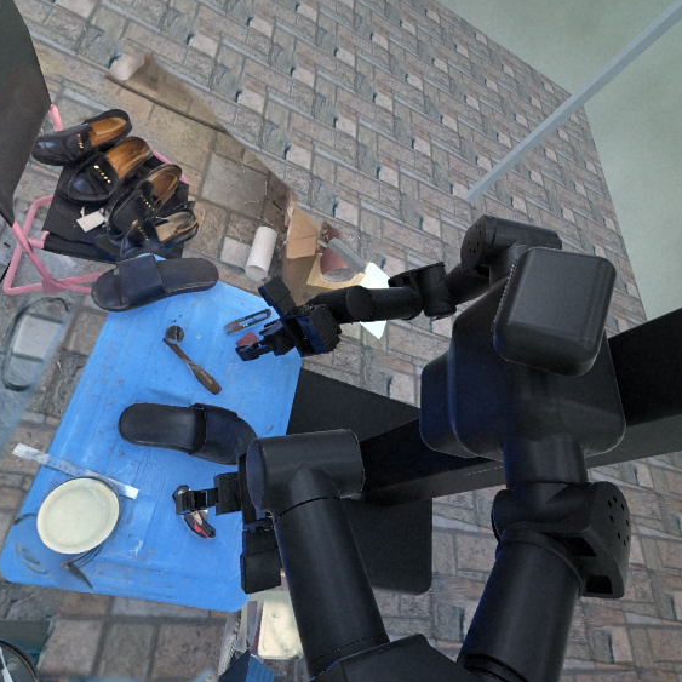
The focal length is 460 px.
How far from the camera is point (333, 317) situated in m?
0.92

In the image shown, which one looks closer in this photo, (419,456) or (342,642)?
(342,642)

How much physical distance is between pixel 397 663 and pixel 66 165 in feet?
4.55

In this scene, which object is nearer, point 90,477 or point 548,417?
point 548,417

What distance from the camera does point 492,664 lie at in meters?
0.41

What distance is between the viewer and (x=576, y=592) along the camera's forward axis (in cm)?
48.7

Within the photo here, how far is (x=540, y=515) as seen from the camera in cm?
55.3

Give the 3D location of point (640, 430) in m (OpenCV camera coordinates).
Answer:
(0.438, 0.131, 0.683)

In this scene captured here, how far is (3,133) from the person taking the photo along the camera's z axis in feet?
3.20

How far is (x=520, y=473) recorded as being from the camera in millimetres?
588

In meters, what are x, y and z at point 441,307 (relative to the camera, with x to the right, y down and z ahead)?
(0.229, -0.079, 1.048)

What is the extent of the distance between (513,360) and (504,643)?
292mm

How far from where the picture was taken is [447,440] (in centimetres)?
78.8

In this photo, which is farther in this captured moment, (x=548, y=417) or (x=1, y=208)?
(x=1, y=208)

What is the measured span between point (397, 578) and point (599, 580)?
90.8 cm

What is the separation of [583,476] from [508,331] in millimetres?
211

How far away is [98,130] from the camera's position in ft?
4.24
